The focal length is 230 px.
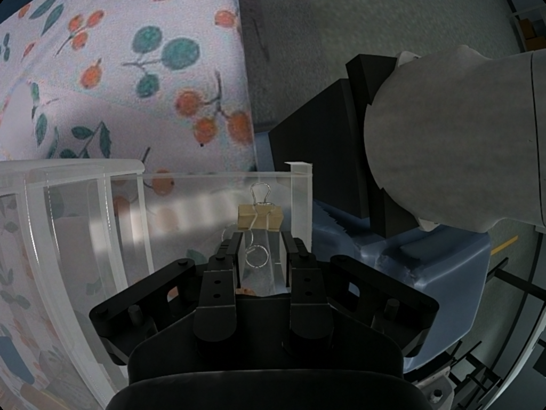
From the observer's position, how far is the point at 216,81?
174 millimetres

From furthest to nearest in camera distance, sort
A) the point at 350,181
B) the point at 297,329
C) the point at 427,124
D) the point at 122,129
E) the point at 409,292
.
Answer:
1. the point at 350,181
2. the point at 122,129
3. the point at 427,124
4. the point at 409,292
5. the point at 297,329

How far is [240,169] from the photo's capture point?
191 millimetres

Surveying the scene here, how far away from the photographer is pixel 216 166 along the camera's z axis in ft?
0.615

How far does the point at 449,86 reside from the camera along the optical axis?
10.5cm

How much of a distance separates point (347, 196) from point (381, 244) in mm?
101

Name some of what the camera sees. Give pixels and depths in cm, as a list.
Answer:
- yellow binder clip (253,218): 17.3 cm

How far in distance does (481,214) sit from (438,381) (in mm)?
422

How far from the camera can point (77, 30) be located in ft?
0.432

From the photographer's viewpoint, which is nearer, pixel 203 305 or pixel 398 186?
pixel 203 305

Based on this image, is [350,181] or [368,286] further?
[350,181]

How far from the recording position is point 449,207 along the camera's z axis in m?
0.142

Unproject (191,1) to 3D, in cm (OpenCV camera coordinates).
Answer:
(-7.7, -19.3, 15.3)

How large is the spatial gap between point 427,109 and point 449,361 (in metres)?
0.482

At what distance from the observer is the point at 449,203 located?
13.7 cm

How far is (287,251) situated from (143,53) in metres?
0.205

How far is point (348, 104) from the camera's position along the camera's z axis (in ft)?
0.655

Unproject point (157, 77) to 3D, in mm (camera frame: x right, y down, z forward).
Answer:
(-100, -110, 163)
